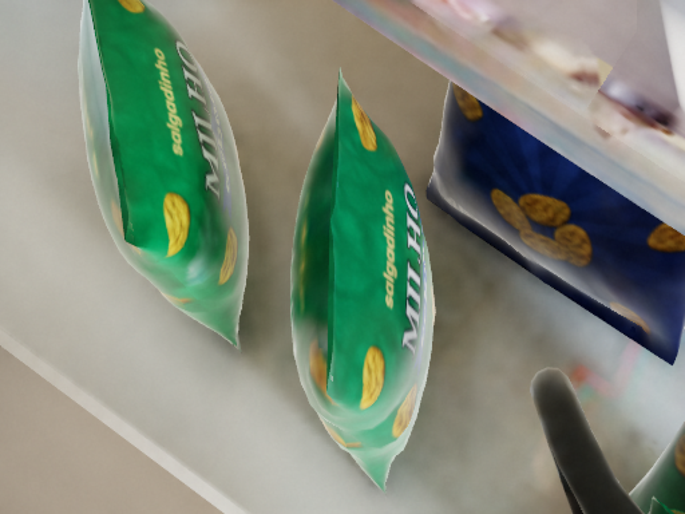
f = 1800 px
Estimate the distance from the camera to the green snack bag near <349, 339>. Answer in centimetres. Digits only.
76.4
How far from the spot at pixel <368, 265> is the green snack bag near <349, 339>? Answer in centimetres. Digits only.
4.1
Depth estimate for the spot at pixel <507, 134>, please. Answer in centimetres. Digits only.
88.8
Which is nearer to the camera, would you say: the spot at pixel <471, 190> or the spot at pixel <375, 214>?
spot at pixel <375, 214>
